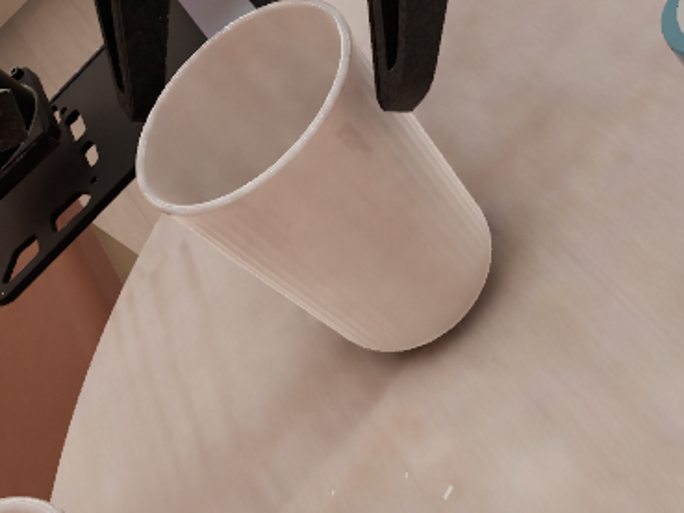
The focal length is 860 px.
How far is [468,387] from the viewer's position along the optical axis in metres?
0.269

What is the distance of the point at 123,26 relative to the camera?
265mm

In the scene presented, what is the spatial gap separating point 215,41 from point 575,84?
132 mm

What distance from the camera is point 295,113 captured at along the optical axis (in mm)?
281

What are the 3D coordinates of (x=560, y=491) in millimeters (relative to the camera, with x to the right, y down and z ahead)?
(60, 64, 236)

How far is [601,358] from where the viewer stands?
248 mm

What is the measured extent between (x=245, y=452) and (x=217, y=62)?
0.136 metres

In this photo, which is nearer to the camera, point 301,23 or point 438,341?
point 301,23

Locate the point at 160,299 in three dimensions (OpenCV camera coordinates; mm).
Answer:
(-79, 19, 380)

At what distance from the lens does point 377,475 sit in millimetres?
272

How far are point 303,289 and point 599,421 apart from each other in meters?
0.091

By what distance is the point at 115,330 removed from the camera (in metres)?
0.387

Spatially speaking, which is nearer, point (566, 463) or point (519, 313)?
point (566, 463)

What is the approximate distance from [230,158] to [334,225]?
0.210 ft

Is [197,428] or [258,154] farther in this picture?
[197,428]

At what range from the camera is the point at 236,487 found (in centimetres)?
30.1

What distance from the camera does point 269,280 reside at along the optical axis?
0.825 feet
